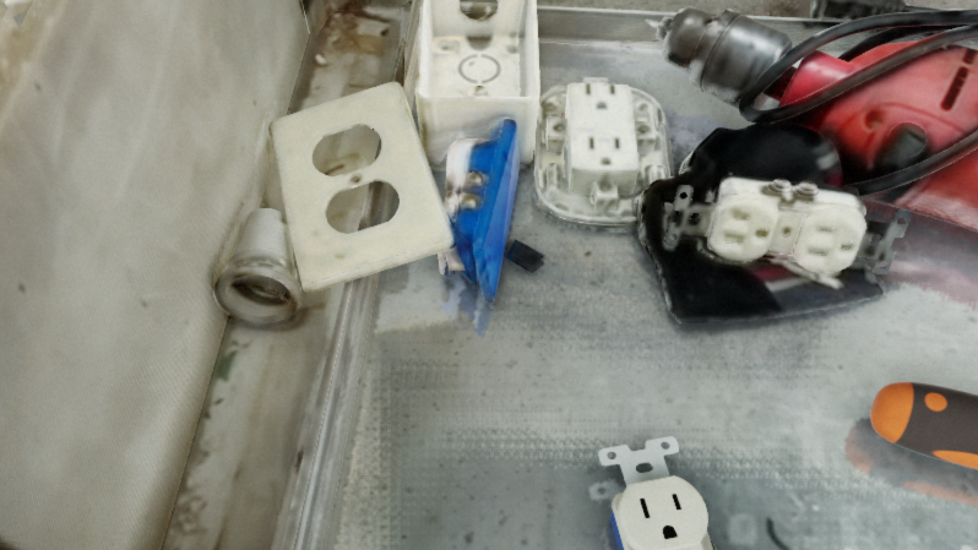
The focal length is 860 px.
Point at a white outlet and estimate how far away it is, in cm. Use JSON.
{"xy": [607, 168], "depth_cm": 42.6}
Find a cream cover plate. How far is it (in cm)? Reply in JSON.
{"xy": [398, 240], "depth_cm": 38.9}
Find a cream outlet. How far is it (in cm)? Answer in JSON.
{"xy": [782, 218], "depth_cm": 39.6}
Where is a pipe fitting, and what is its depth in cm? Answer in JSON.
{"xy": [275, 294], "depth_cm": 41.4}
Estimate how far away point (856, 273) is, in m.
0.418
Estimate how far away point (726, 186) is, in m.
0.399
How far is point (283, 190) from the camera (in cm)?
41.6
